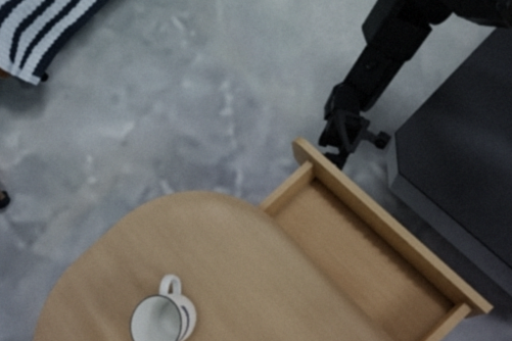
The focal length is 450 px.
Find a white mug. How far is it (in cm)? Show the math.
Location: (151, 335)
Opposite edges: (143, 299), (185, 338)
Size in pixels = sqrt((185 - 143)^2 + (338 - 299)^2) = 57 px
Physical size: about 9.1 cm
Distance from the camera = focal length * physical size / size in pixels = 450 * 9.1 / 57 = 71.8 cm
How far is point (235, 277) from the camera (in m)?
0.743
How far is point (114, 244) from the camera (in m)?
0.802
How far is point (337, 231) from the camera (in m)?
0.837
